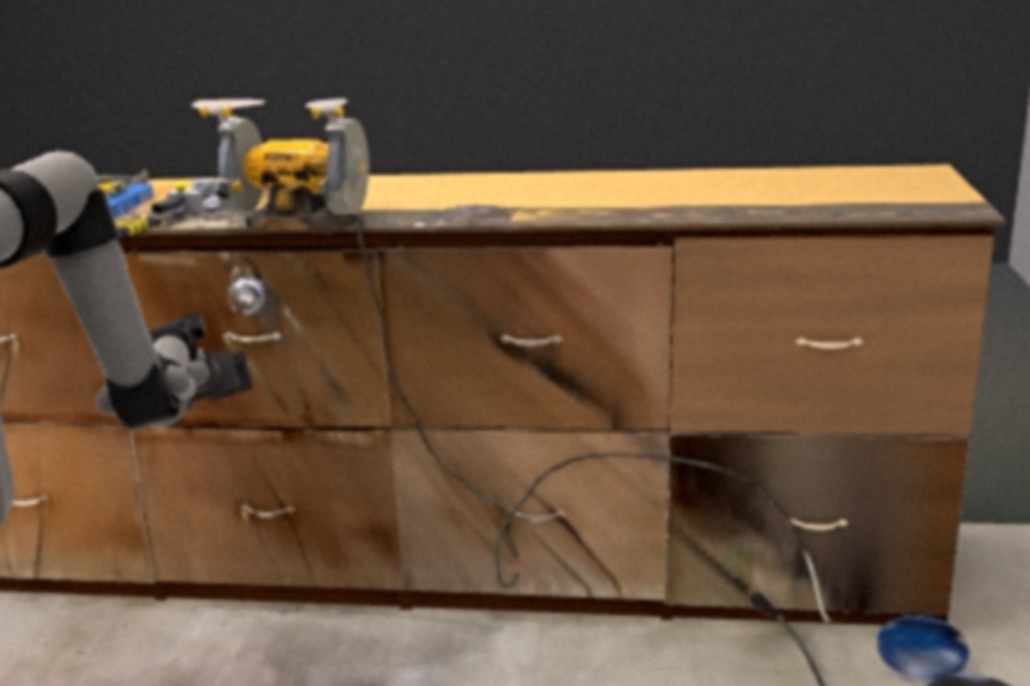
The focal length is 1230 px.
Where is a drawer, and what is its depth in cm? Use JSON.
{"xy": [199, 523], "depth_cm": 254.0}
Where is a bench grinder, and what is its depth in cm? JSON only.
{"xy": [340, 181], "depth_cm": 220.5}
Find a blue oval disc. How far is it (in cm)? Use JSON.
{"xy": [949, 655], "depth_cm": 223.4}
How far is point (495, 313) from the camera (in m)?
2.267
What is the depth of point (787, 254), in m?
2.147
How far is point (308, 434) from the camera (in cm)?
242.2
